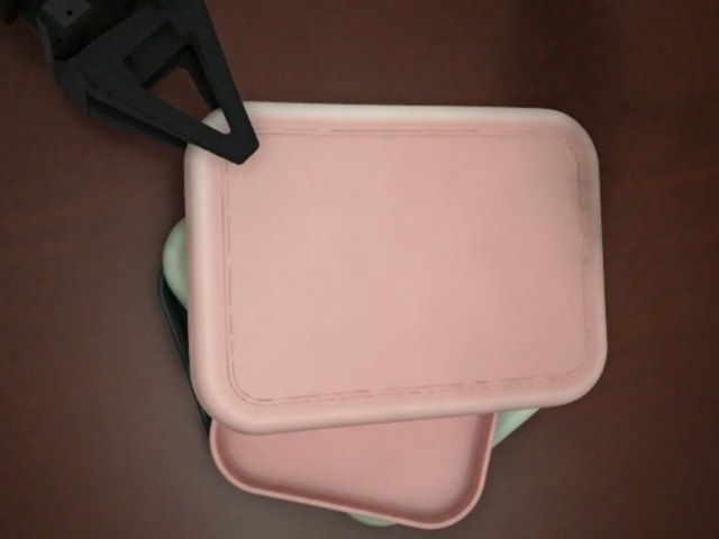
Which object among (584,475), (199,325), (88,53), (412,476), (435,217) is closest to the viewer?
(88,53)

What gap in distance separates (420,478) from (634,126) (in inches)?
11.50

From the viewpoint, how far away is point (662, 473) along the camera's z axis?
565 mm

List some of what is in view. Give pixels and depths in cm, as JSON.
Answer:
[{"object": "pink tray", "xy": [328, 292], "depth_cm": 41.3}]

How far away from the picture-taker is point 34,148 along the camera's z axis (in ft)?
1.72

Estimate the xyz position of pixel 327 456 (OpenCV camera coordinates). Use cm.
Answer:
(-2.0, 11.4, 50.0)

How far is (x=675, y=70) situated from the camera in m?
0.59

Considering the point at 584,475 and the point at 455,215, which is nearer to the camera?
the point at 455,215

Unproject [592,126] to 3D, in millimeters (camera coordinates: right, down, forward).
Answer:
(165, -102, 582)

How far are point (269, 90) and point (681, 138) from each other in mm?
297

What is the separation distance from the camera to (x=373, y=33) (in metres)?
0.56

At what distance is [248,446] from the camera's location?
1.619 ft

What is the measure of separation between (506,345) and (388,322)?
0.227 feet

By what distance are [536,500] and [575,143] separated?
0.24 m

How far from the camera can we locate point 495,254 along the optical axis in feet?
1.46

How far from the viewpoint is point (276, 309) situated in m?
0.40

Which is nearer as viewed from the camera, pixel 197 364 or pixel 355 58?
pixel 197 364

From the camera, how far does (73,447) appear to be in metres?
0.51
